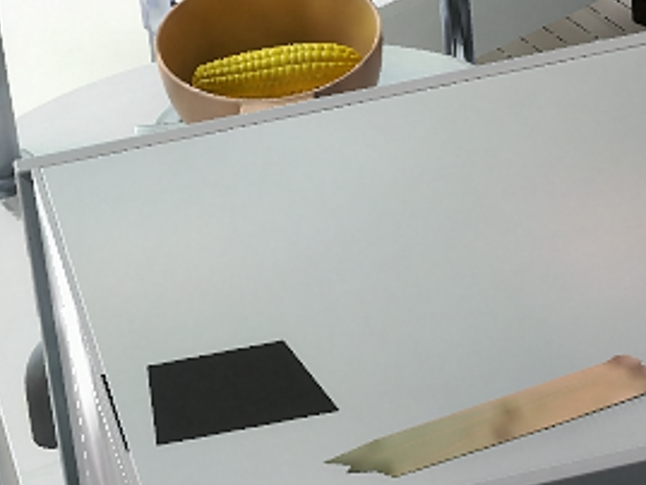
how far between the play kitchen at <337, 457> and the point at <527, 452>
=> around 7 centimetres
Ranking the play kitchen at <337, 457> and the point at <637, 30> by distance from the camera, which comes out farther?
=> the point at <637, 30>
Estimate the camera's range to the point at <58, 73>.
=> around 413 centimetres
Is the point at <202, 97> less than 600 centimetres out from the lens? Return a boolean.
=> true
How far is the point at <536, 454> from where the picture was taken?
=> around 165 centimetres
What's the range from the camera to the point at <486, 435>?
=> around 166 centimetres
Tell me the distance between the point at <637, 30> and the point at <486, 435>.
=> around 247 centimetres
